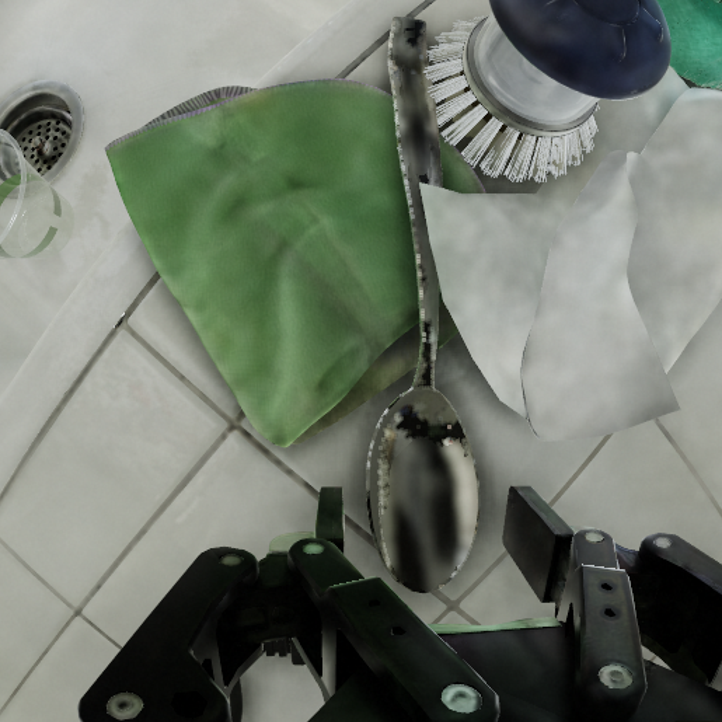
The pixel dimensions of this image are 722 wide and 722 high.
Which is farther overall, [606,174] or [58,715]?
[58,715]

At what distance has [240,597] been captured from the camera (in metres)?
0.10

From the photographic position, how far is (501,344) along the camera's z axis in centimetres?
17.0

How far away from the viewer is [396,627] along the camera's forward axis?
0.08 meters

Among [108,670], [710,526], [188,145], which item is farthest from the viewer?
[710,526]

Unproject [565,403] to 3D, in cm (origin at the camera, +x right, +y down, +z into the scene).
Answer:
(4.9, 0.9, 11.8)

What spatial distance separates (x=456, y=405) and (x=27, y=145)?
46.0 cm

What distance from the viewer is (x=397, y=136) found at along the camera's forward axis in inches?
6.65

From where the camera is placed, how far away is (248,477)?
17.9 centimetres

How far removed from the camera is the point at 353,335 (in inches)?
6.75

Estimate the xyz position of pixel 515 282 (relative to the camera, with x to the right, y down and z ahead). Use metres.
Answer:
(0.051, -0.026, 0.165)

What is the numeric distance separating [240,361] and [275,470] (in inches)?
1.64

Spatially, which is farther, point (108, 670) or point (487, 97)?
point (487, 97)

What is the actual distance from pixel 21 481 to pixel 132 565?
2.28 inches

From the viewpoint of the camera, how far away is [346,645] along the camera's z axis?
0.09m

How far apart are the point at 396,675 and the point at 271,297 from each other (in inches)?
5.04

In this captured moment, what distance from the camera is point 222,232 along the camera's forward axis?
0.550 ft
